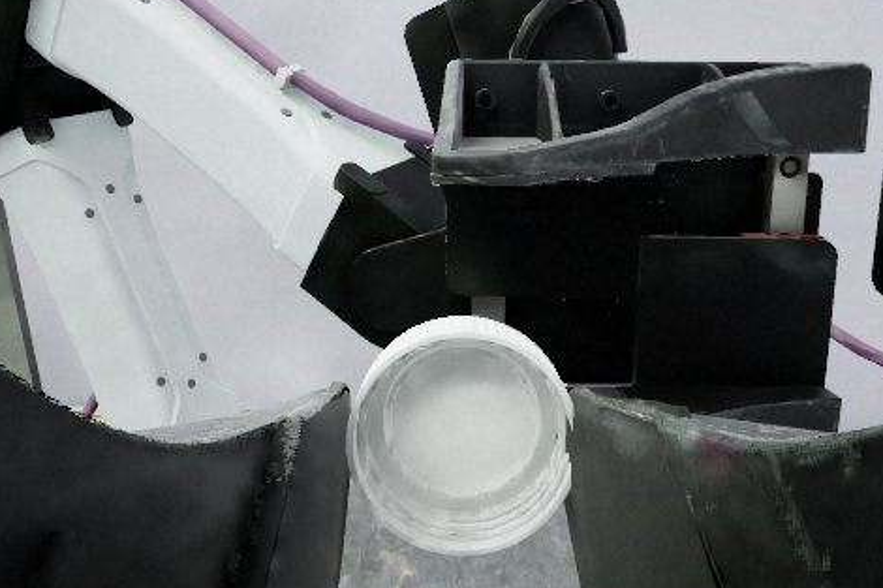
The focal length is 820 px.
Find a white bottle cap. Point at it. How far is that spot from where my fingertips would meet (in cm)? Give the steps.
Where the fingertips would meet: at (462, 383), depth ≈ 11.3 cm
White bottle cap: at (474, 429), depth ≈ 12.2 cm
Forward = object depth - fingertip depth = 12.2 - 11.3 = 0.9 cm
Right of the fingertips ≈ 0.2 cm
Down from the fingertips ≈ 0.8 cm
Total distance = sqrt(forward^2 + right^2 + down^2) = sqrt(0.9^2 + 0.2^2 + 0.8^2) = 1.2 cm
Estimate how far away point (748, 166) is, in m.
0.23
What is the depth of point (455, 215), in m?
0.21
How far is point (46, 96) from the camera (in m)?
0.42
